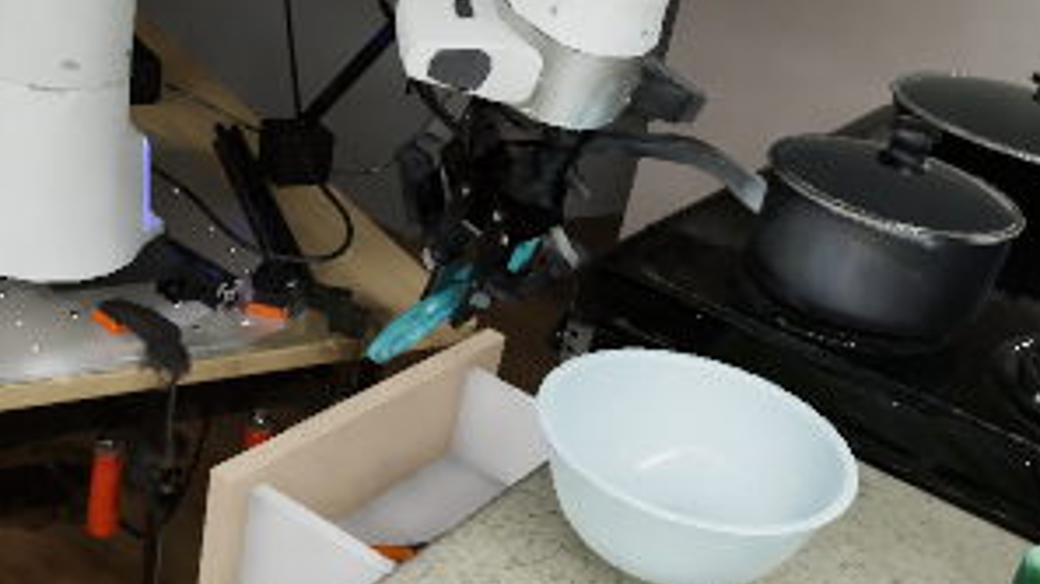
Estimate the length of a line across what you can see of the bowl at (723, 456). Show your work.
True span ≈ 17.2 cm
Edges: (554, 470), (857, 470)
Span in pixels = 857 - 554 = 303 px
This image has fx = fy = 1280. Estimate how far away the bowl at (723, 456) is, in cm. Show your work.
Depth = focal length * true span / span in pixels = 1280 * 17.2 / 303 = 72.7 cm
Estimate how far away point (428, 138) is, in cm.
77.3
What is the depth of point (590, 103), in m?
0.661
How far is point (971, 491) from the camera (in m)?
0.856
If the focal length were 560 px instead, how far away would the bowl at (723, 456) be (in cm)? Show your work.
Depth = focal length * true span / span in pixels = 560 * 17.2 / 303 = 31.8 cm
